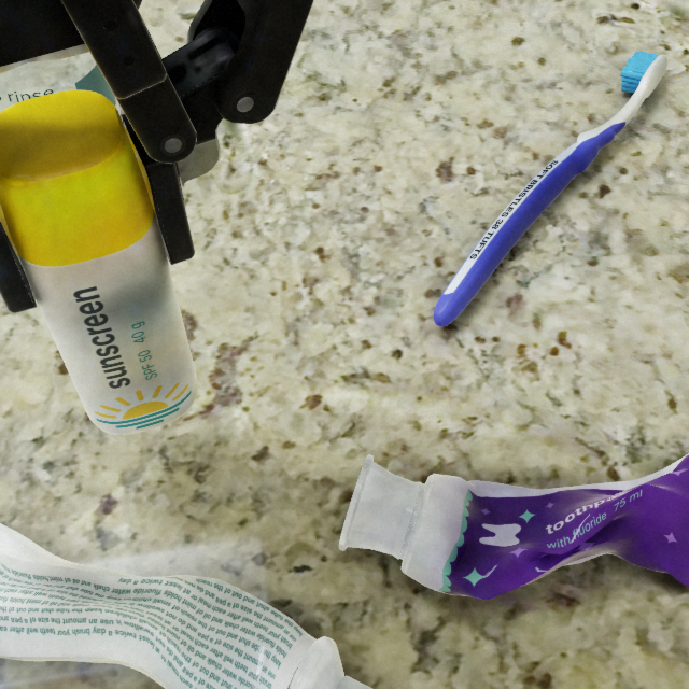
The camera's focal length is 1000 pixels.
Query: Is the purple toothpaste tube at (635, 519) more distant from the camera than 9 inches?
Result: yes
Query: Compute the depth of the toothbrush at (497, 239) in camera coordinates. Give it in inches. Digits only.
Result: 15.4
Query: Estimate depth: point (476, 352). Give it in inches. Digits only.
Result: 14.9
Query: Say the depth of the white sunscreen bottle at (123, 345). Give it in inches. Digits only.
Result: 10.7
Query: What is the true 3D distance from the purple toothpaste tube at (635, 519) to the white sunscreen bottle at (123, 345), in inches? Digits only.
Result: 6.5
